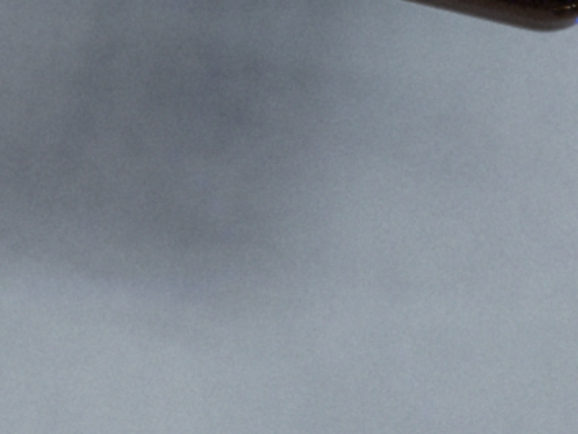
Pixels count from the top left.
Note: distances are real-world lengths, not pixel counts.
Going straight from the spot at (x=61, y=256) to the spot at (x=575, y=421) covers 3.4 in.
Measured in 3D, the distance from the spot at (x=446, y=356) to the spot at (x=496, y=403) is 0.4 in.
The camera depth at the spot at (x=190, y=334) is 8.1 in.
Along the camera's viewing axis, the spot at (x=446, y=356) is 8.2 in out.
